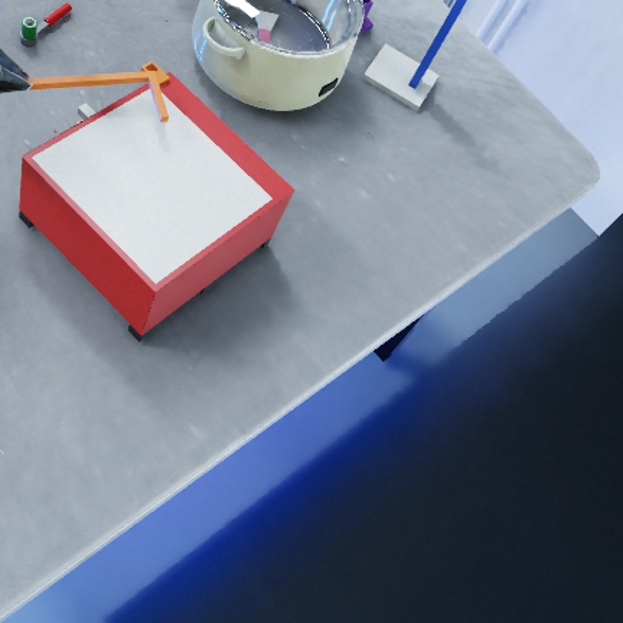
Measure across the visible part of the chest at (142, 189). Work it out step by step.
Real span ~ 26.5 cm
Edges: (78, 122), (223, 273)
Span in the image = sqrt((223 - 78)**2 + (273 - 122)**2) = 209 px
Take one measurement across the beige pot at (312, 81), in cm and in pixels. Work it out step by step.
Real span ~ 23.2 cm
Edges: (193, 45), (342, 75)
Span in the image = sqrt((342 - 193)**2 + (75 - 45)**2) = 152 px
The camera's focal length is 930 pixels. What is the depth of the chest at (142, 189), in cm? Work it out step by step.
Depth = focal length * real span / span in the image = 930 * 26.5 / 209 = 117.9 cm
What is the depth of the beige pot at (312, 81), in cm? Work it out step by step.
Depth = focal length * real span / span in the image = 930 * 23.2 / 152 = 141.9 cm
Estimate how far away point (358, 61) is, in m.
1.547
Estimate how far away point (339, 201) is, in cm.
139.2
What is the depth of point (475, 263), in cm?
139.8
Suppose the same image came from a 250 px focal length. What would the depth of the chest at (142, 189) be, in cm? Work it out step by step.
Depth = focal length * real span / span in the image = 250 * 26.5 / 209 = 31.7 cm
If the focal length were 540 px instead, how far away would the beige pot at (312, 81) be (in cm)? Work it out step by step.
Depth = focal length * real span / span in the image = 540 * 23.2 / 152 = 82.4 cm
